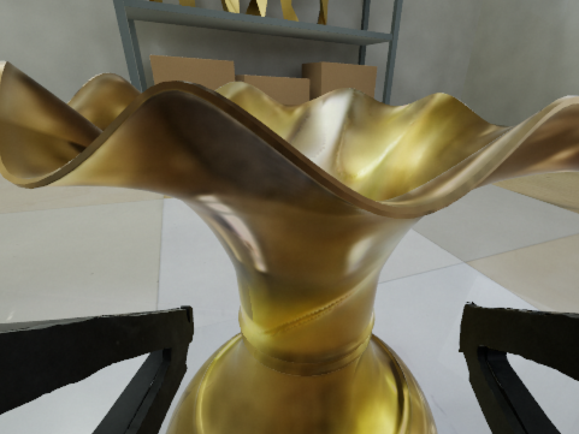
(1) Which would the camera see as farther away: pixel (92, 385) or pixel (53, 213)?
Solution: pixel (53, 213)
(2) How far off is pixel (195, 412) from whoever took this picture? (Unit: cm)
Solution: 11.1
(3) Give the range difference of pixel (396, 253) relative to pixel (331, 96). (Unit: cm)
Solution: 52.1
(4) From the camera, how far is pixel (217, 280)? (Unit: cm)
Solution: 56.5
